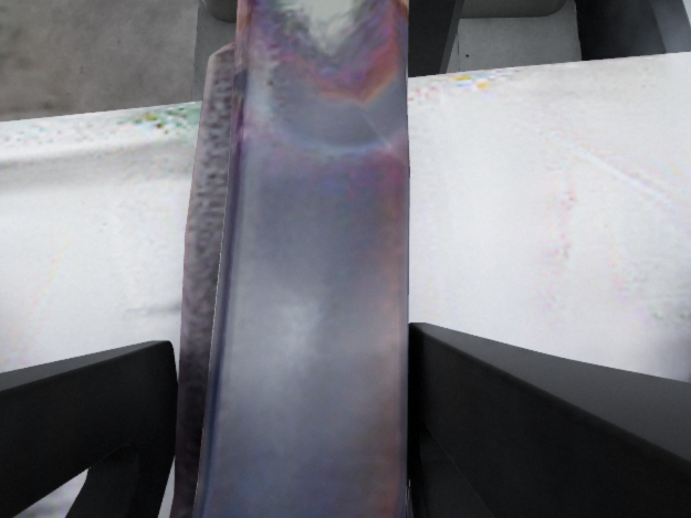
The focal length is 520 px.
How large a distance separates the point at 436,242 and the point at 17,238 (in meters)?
0.081

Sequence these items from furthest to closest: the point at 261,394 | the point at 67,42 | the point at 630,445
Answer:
the point at 67,42 > the point at 261,394 > the point at 630,445

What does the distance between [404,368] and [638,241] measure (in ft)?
0.224

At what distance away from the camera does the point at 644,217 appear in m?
0.099

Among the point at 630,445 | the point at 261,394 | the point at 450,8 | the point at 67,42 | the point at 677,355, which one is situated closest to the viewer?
the point at 630,445

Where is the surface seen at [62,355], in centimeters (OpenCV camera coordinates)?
(-5.2, 1.8, 9.6)

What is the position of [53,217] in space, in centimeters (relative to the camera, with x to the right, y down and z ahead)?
(-5.7, -0.8, 10.3)

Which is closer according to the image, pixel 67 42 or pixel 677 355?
pixel 677 355

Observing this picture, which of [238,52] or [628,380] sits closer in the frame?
[628,380]

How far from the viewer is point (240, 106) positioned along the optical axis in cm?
6.0

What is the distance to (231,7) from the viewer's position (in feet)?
2.188

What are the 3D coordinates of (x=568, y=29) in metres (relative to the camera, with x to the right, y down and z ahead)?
(0.288, -0.297, 0.676)

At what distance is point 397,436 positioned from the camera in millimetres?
50

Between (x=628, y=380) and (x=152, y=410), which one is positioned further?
(x=152, y=410)

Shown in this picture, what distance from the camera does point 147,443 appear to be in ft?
0.206

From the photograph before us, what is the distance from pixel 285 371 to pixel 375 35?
0.132 ft

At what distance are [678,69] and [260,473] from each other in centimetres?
11.1

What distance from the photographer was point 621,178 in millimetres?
101

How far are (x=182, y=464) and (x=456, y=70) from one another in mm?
677

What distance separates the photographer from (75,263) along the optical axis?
0.100 meters

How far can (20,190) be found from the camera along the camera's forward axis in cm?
10.5

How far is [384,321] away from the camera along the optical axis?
5.4 centimetres

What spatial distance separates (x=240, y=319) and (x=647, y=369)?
76 mm
